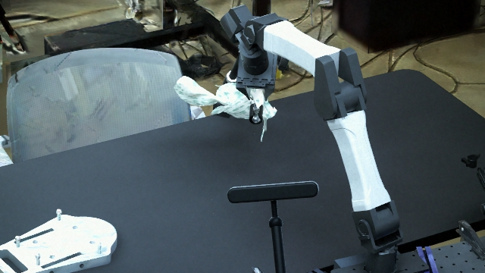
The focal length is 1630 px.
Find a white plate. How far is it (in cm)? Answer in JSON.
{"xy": [68, 246], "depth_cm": 345.2}
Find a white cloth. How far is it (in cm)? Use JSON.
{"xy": [197, 95], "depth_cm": 369.9}
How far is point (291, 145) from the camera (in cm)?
389.4
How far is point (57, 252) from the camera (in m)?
3.431
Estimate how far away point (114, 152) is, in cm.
384.1
